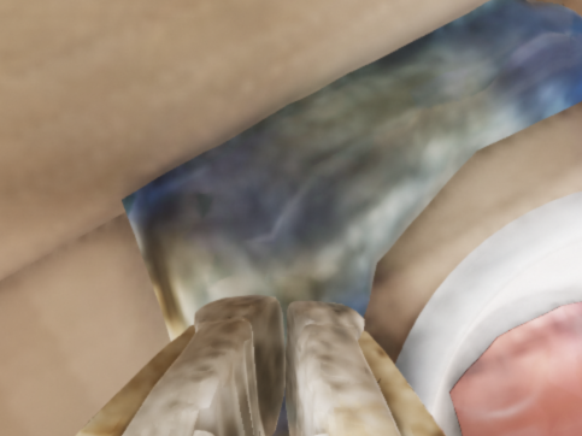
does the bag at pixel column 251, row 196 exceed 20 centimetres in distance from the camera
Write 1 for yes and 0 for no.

0

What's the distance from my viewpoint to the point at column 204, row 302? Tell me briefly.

Close to 12 centimetres.

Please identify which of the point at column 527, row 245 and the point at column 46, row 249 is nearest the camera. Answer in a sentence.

The point at column 527, row 245 is closer to the camera.

